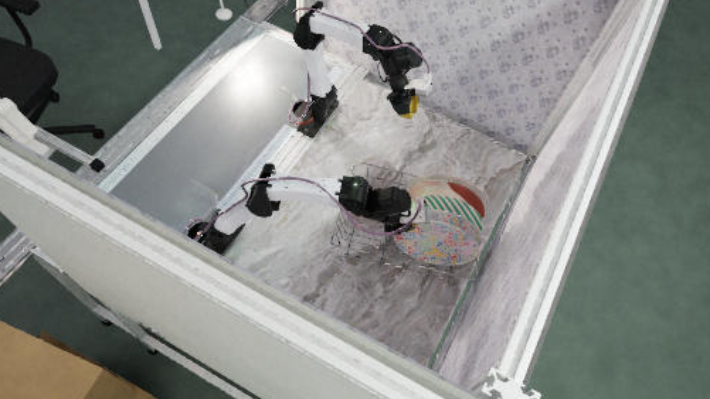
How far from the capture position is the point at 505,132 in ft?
6.42

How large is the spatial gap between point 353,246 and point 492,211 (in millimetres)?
505

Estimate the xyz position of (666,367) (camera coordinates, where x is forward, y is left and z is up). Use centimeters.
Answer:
(233.3, -143.9, -77.4)

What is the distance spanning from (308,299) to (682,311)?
1988mm

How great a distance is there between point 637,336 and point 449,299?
1355mm

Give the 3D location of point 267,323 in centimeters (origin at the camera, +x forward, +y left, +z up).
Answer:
(59.3, 10.1, -14.3)

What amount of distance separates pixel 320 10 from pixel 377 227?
69.4cm

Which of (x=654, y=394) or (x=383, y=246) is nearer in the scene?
(x=383, y=246)

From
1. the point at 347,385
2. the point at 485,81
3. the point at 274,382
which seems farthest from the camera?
the point at 485,81

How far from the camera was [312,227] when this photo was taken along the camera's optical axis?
1696mm

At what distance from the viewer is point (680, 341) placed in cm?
240.2

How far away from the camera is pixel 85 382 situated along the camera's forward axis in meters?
1.41

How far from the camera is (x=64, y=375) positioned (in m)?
1.41

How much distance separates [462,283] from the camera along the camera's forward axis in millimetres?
1630

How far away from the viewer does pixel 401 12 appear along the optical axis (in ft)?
5.88

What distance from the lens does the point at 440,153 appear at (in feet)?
6.21

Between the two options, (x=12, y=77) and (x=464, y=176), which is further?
(x=12, y=77)
